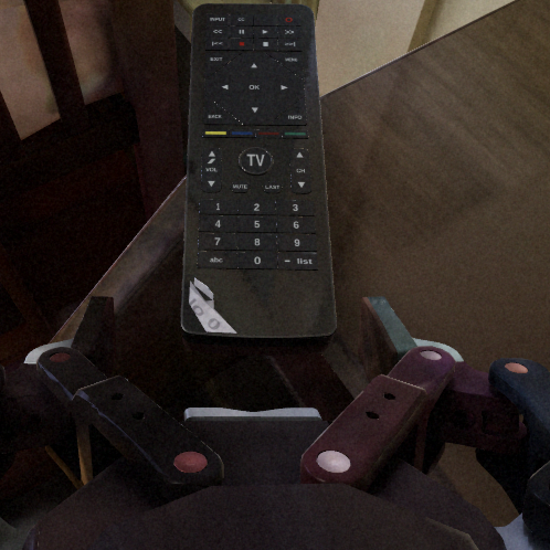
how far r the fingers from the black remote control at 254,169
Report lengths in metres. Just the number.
0.057

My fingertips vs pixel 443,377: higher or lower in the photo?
higher

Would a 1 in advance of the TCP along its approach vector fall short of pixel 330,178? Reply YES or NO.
YES

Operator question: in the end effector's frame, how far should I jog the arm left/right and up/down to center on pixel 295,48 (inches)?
1.1 right / 3.2 up

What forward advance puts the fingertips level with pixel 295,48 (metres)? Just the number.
0.086

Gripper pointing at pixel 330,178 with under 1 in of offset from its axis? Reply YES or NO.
NO

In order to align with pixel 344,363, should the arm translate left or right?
right

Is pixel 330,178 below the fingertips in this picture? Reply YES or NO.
NO

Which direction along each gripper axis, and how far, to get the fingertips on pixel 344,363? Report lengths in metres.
0.040 right / 0.025 down / 0.009 forward

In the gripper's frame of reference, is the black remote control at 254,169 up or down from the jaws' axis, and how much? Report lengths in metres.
0.040 up

